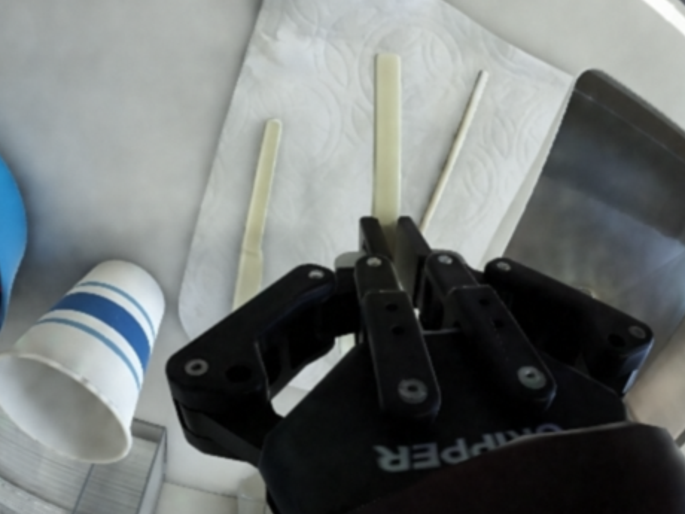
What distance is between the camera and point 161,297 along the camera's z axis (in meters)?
0.26

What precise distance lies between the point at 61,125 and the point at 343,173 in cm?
17.7

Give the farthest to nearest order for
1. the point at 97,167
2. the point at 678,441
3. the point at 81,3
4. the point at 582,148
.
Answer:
the point at 678,441
the point at 582,148
the point at 97,167
the point at 81,3

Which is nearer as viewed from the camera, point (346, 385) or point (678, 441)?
point (346, 385)

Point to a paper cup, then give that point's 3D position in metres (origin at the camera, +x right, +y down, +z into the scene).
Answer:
(82, 403), at (-0.163, 0.096, 0.215)

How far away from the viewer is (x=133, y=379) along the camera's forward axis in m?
0.19

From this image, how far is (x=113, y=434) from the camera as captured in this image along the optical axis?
19.9 centimetres

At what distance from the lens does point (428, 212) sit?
0.24 meters

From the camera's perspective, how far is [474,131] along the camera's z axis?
0.22 meters

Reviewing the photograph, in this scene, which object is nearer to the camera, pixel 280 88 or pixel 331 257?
pixel 280 88

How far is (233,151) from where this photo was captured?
0.22 meters

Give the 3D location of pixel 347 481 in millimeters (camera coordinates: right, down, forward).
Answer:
(2, 38, 63)

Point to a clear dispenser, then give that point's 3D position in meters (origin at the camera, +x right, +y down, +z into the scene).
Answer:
[113, 511], at (-0.175, 0.206, 0.247)

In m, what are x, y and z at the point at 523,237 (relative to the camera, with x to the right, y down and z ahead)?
(0.216, -0.022, 0.459)

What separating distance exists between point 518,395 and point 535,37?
0.21 meters

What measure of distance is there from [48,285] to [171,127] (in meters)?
0.17

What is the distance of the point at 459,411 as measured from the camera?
77mm

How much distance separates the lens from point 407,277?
0.15m

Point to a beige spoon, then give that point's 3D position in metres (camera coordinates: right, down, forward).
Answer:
(389, 79), at (0.018, -0.065, 0.141)
